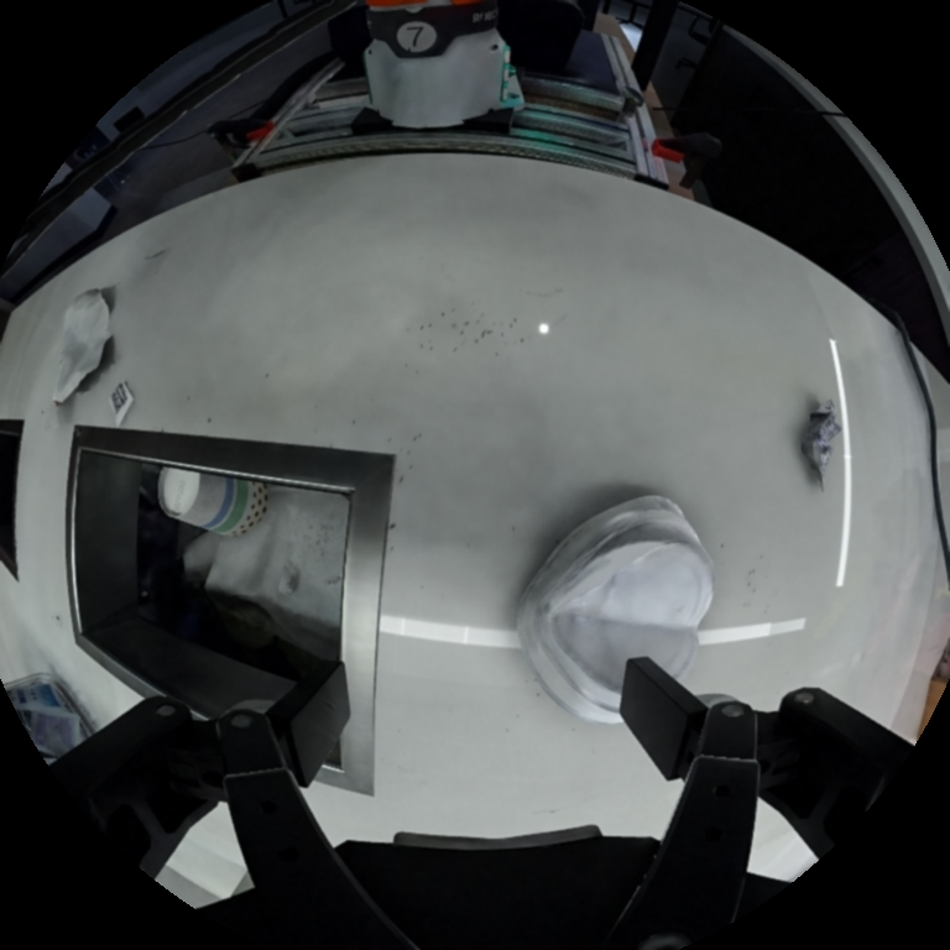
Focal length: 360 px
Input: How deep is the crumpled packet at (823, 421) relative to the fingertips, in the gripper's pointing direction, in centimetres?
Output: 2.4 cm along the approach axis.
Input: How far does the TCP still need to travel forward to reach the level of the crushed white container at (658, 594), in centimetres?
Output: Something like 2.1 cm.
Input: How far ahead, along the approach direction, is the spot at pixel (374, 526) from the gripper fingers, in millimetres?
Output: Around 37 mm forward.
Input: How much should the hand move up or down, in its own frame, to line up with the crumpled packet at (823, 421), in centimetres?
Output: The gripper should go 10.2 cm up.
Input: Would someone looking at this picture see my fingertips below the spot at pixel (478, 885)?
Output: No.
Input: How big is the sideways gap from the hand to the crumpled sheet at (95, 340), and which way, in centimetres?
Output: 31.6 cm to the left, roughly.
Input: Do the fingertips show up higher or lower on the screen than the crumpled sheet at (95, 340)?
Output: The fingertips are lower in the picture.
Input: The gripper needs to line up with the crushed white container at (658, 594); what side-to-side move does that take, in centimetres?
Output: Around 7.2 cm to the right.
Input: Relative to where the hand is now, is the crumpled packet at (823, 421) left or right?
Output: I'd say right.
